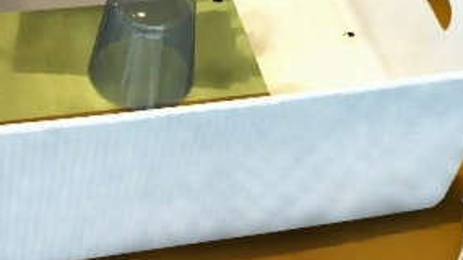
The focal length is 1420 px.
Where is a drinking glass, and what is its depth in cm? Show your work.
Pixel: (147, 47)
Edge pixels: (96, 38), (194, 41)
Size in pixels = sqrt((194 - 96)**2 + (41 - 38)**2) = 98 px
Physical size ~ 6.9 cm
Depth = focal length * physical size / size in pixels = 1420 * 6.9 / 98 = 100.0 cm
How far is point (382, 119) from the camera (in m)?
0.946
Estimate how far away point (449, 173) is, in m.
1.024
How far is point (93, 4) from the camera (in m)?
1.135
